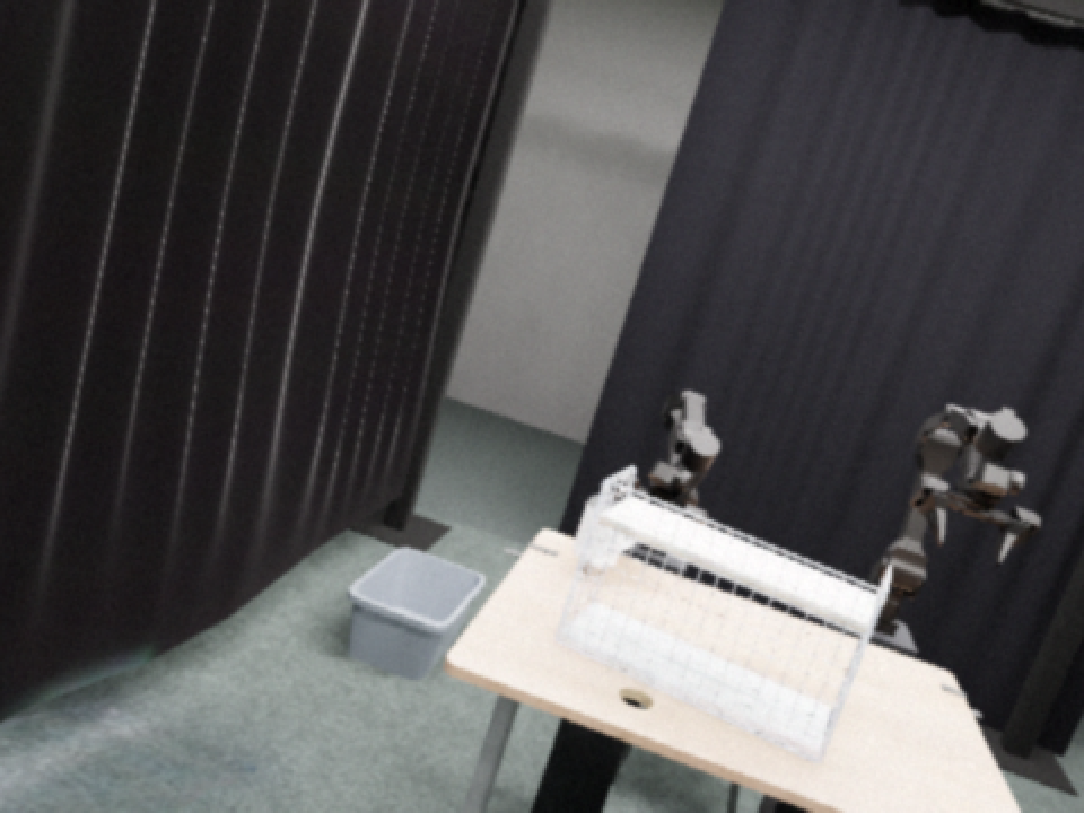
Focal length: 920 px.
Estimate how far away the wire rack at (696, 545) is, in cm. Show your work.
Actual span ≈ 42.0 cm
Edge pixels: (578, 561), (860, 667)
Span in pixels = √((860 - 578)² + (667 - 561)²) = 301 px
Depth = focal length · actual span / span in pixels = 920 · 42.0 / 301 = 128.4 cm
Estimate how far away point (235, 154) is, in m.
1.70
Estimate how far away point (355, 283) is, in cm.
236.6
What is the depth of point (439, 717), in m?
2.23
